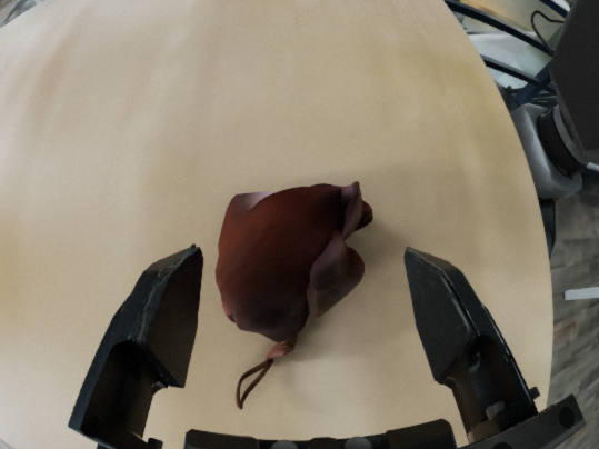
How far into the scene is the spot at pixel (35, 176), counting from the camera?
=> Approximately 17.6 centimeters
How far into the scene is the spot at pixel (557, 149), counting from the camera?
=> Approximately 21.8 centimeters
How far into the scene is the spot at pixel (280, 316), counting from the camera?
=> Approximately 11.9 centimeters
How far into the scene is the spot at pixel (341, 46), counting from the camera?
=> Approximately 22.9 centimeters
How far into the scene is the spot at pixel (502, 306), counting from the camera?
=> Approximately 17.9 centimeters
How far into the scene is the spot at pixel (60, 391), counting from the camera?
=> Approximately 13.5 centimeters
